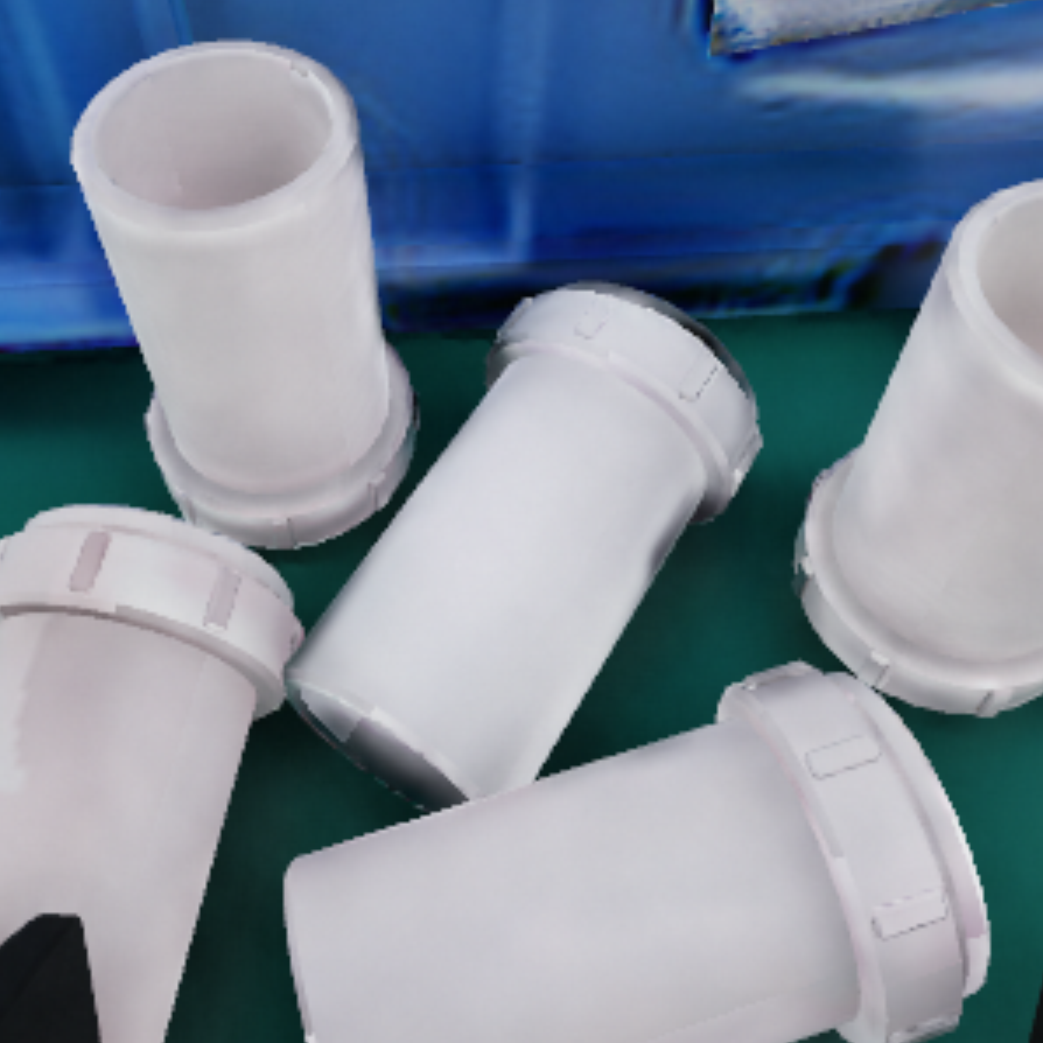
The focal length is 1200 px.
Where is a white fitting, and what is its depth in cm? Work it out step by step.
Position in the image: (495, 915)
Opposite edges: (297, 1003), (958, 825)
Apparent span = √((958 − 297)² + (1003 − 825)²) = 685 px
True span ≈ 5.0 cm
Depth = focal length × true span ÷ apparent span = 1200 × 5.0 ÷ 685 = 8.8 cm
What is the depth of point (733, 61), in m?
0.137
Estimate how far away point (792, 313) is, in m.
0.153
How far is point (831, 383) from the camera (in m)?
0.150
